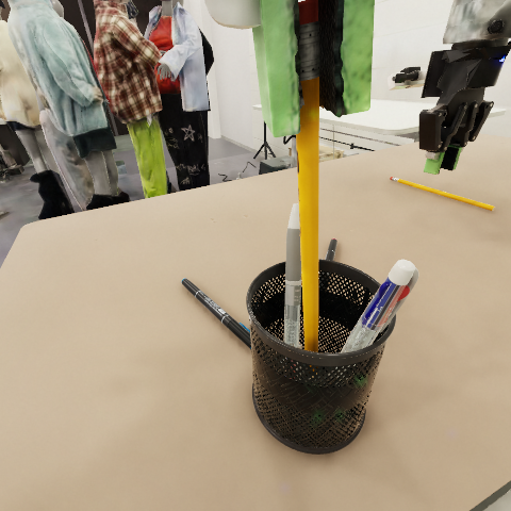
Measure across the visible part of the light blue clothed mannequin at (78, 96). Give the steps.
Physical size ≈ 36.7 cm
Edge pixels: (45, 111), (100, 87)
Apparent size = sqrt((100 - 45)^2 + (111 - 87)^2) = 60 px
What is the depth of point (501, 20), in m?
0.349
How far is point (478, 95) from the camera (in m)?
0.434
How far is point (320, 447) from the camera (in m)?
0.185
